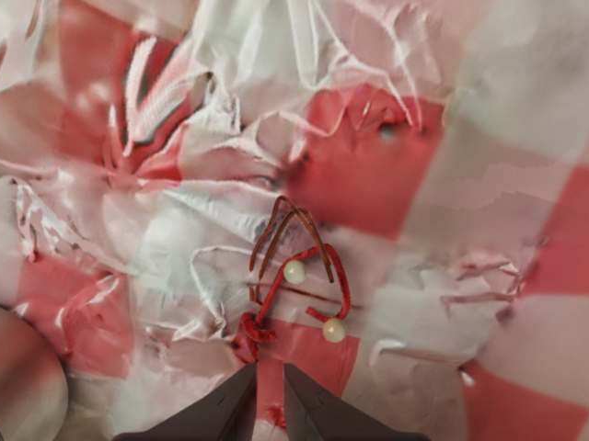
Distance from the end of the fingers to point 161,128, please. Report lengths in centimetres. A rough figure will do. Don't use digits. eleven centimetres
Point 486,13: how far in front of the fingers, along the direction the hand points in centimetres? A rough figure will do. Don't use digits. three centimetres
To center point 486,13 on the gripper's axis, what sideways and vertical motion is required in centimetres? A rough figure will do. Don't use digits. eight centimetres to the right, fourteen centimetres up
Alignment to point 198,145, two components please: lateral and vertical. Report lengths in centimetres. A rough figure will do. Don't use digits. three centimetres to the left, nine centimetres up
how far do the fingers have to go forward to get to point 198,145
Report lengths in centimetres. A rough figure will do. Don't use digits. three centimetres
